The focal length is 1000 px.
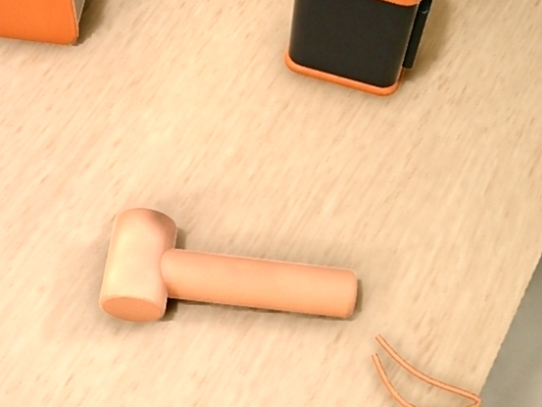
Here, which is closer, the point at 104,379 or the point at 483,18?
the point at 104,379

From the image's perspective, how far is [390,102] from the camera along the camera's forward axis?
613 mm

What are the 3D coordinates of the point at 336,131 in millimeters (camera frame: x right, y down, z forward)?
(39, -43, 600)

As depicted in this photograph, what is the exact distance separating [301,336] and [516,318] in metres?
0.916

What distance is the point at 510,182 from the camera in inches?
23.17

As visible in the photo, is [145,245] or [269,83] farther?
[269,83]

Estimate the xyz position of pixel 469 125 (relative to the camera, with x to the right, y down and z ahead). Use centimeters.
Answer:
(12.1, -4.8, 60.8)

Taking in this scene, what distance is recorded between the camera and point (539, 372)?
134.5 centimetres

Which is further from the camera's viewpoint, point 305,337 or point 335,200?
point 335,200

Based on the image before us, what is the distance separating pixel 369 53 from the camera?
584 millimetres

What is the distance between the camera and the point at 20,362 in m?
0.516

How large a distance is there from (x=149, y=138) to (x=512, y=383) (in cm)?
88.8

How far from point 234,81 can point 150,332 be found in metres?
0.172

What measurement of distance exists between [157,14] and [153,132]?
0.091m

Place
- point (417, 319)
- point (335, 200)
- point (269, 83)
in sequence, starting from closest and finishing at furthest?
point (417, 319)
point (335, 200)
point (269, 83)

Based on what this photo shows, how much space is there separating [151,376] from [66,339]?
49mm

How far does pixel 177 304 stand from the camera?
0.537 m

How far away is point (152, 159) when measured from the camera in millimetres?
583

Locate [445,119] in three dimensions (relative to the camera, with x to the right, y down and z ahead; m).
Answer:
(0.107, -0.051, 0.609)

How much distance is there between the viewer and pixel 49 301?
1.751ft

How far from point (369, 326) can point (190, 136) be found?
156 millimetres

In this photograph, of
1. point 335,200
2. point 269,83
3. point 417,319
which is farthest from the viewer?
point 269,83

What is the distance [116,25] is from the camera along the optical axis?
63.1 cm
